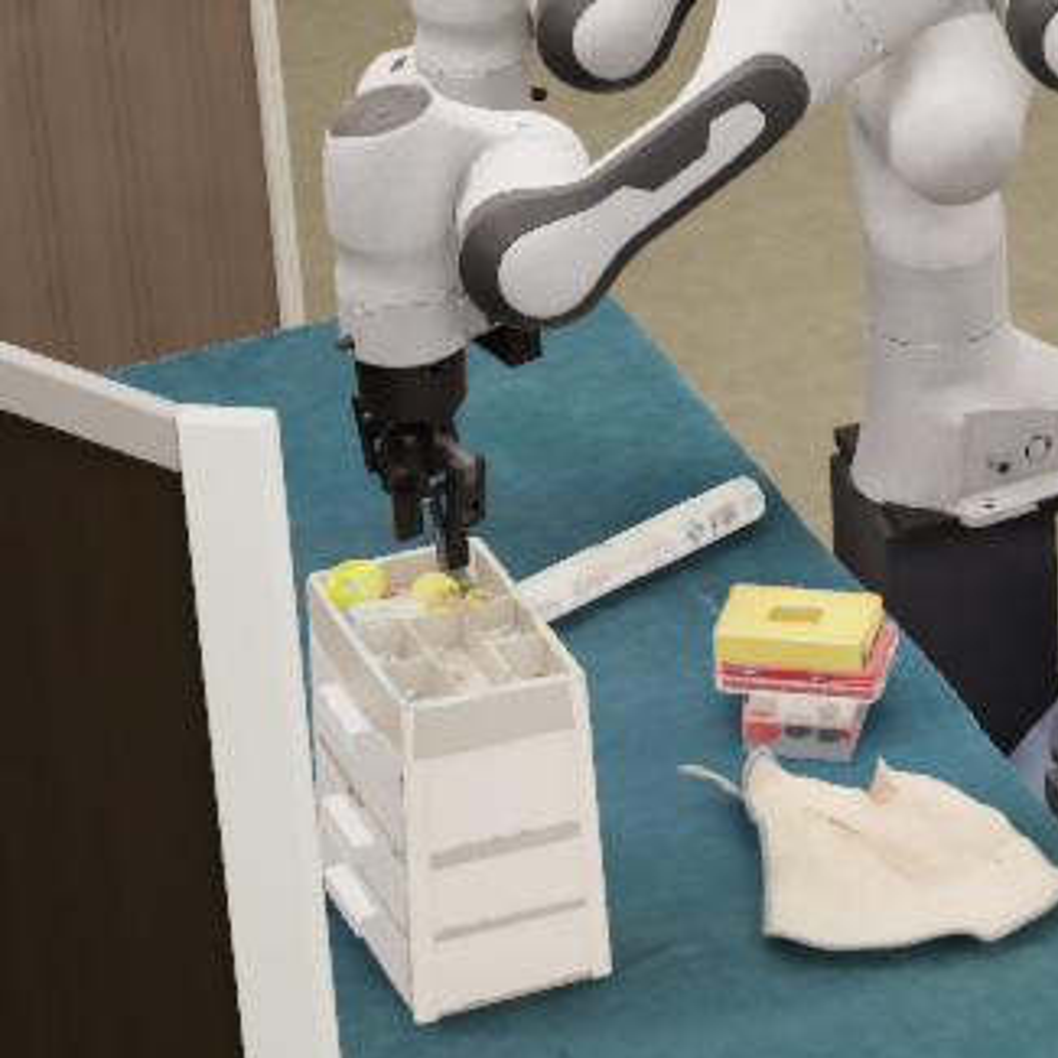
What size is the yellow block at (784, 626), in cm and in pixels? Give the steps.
Physical size ≈ 11.9 cm
Endpoints: (716, 621), (878, 633)
Size in pixels = √((878 - 716)² + (633 - 621)²) = 162 px
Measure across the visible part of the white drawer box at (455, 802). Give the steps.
Physical size ≈ 27.6 cm
Endpoints: (439, 610), (474, 1008)
Size in pixels = √((474 - 439)² + (1008 - 610)²) = 400 px
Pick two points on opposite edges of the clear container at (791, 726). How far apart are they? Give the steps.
Physical size ≈ 8.2 cm
Endpoints: (745, 723), (856, 731)
Size in pixels = √((856 - 745)² + (731 - 723)²) = 111 px
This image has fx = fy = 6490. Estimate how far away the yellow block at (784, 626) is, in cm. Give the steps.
Distance from the camera = focal length × physical size / size in pixels = 6490 × 11.9 / 162 = 476.7 cm
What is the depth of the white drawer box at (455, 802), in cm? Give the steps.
Distance from the camera = focal length × physical size / size in pixels = 6490 × 27.6 / 400 = 447.8 cm
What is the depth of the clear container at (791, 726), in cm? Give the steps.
Distance from the camera = focal length × physical size / size in pixels = 6490 × 8.2 / 111 = 479.4 cm
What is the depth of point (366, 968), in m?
4.521
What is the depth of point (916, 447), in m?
5.009
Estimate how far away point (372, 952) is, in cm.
453.4
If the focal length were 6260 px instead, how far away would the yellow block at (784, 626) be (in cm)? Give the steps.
Distance from the camera = focal length × physical size / size in pixels = 6260 × 11.9 / 162 = 459.8 cm
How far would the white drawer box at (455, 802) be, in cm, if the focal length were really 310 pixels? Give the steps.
Distance from the camera = focal length × physical size / size in pixels = 310 × 27.6 / 400 = 21.4 cm
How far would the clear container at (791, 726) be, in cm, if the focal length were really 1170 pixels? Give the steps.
Distance from the camera = focal length × physical size / size in pixels = 1170 × 8.2 / 111 = 86.4 cm
